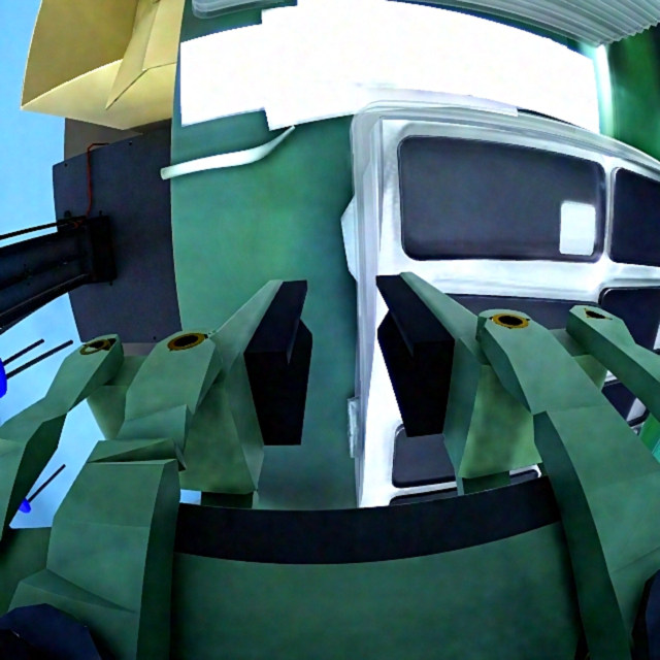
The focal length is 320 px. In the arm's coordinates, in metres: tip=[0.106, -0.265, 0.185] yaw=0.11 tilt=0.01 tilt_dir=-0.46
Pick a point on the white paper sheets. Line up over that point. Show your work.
White paper sheets: at (408, 54)
Going straight down, the gripper lands at: (334, 244)
Error right in the image: about 0.067 m
Error up in the image: about 0.154 m
Image right, in the arm's axes = (cos(yaw), sin(yaw)) = (cos(0.11), sin(0.11)) = (0.994, 0.110)
Image up, in the arm's axes = (-sin(yaw), cos(yaw)) = (-0.110, 0.994)
Move = error right * image right + error up * image up = 0.067 * (0.994, 0.110) + 0.154 * (-0.110, 0.994) = (0.050, 0.160) m
New position = tip + move = (0.106, -0.265) + (0.050, 0.160) = (0.156, -0.105) m
Length of the move = sqrt(0.050^2 + 0.160^2) = 0.168 m
Lined up before moving (within 0.02 m)? 0.168 >= 0.02, so no
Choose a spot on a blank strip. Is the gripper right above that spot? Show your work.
Blank strip: at (235, 84)
Going straight down, the gripper lands at: (334, 244)
Error right in the image: about -0.067 m
Error up in the image: about 0.139 m
Image right, in the arm's axes = (cos(yaw), sin(yaw)) = (cos(0.11), sin(0.11)) = (0.994, 0.110)
Image up, in the arm's axes = (-sin(yaw), cos(yaw)) = (-0.110, 0.994)
Move = error right * image right + error up * image up = -0.067 * (0.994, 0.110) + 0.139 * (-0.110, 0.994) = (-0.082, 0.131) m
New position = tip + move = (0.106, -0.265) + (-0.082, 0.131) = (0.024, -0.134) m
Length of the move = sqrt((-0.082)^2 + 0.131^2) = 0.155 m
Lined up (within 0.02 m)? 0.155 >= 0.02, so no
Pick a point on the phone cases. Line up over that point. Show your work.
Phone cases: at (516, 219)
Going straight down, the gripper lands at: (334, 244)
Error right in the image: about 0.126 m
Error up in the image: about 0.022 m
Image right, in the arm's axes = (cos(yaw), sin(yaw)) = (cos(0.11), sin(0.11)) = (0.994, 0.110)
Image up, in the arm's axes = (-sin(yaw), cos(yaw)) = (-0.110, 0.994)
Move = error right * image right + error up * image up = 0.126 * (0.994, 0.110) + 0.022 * (-0.110, 0.994) = (0.123, 0.036) m
New position = tip + move = (0.106, -0.265) + (0.123, 0.036) = (0.229, -0.229) m
Length of the move = sqrt(0.123^2 + 0.036^2) = 0.128 m
Lined up before moving (within 0.02 m)? 0.128 >= 0.02, so no
